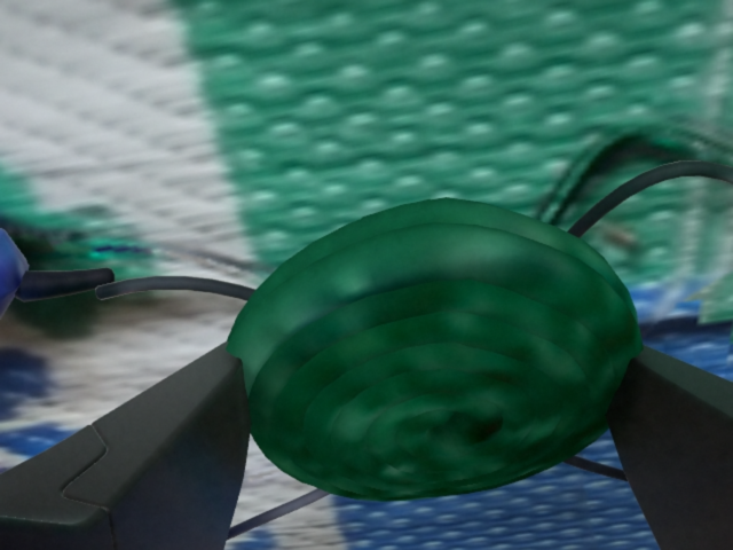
Of the black power cord located at (622, 195) and the dark green disc located at (487, 397), the one nearer the lens is the dark green disc.
The spot at (246, 56) lies at roughly 14.1 centimetres from the camera.
When the spot at (578, 67) and the spot at (272, 493) are compared by camera distance, the farther is the spot at (272, 493).
